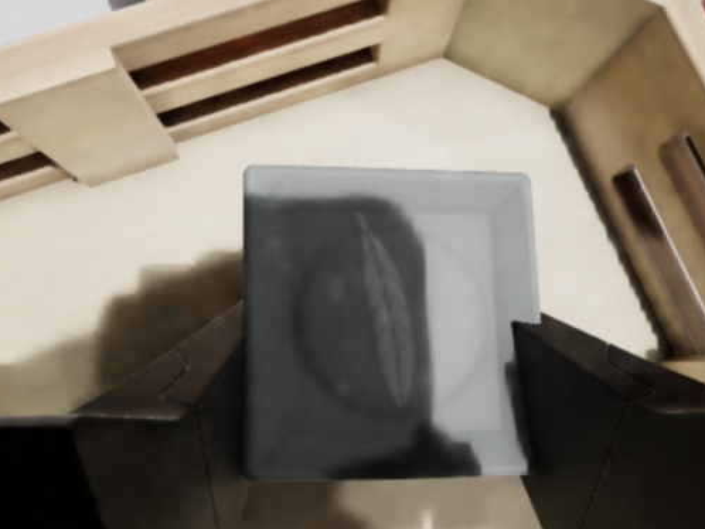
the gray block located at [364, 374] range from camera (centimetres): 8
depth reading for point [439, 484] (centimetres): 13
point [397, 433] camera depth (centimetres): 8
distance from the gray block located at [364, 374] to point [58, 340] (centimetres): 11
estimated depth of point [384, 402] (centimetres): 8
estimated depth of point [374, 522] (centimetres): 13
